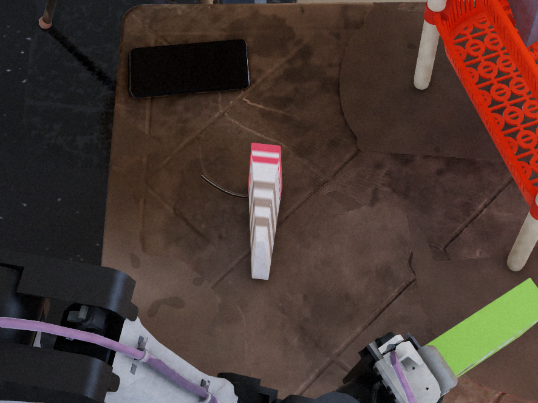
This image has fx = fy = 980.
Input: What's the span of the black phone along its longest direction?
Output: 14.9 cm
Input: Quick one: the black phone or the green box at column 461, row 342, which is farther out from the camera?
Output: the black phone
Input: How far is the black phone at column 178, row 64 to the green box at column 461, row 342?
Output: 53.1 cm
